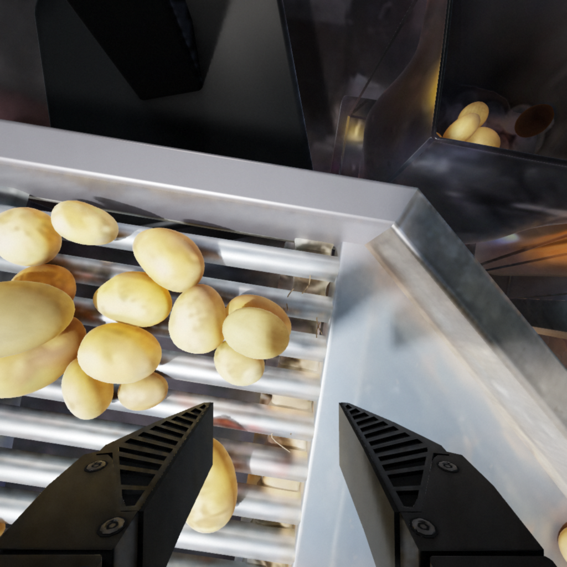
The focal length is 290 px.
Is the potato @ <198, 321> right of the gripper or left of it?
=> Left.
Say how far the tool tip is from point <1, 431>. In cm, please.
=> 22.8 centimeters.
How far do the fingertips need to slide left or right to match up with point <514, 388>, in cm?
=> Right by 15.1 centimeters.
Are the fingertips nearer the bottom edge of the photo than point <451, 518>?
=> No.
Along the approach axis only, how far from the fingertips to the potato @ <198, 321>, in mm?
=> 51 millimeters.
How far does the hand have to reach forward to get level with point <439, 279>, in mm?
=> 36 millimeters.
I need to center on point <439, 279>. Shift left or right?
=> Right.
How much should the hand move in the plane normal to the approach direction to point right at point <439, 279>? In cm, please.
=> Right by 9.6 centimeters, up by 7.1 centimeters.
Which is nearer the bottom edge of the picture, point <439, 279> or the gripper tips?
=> The gripper tips.
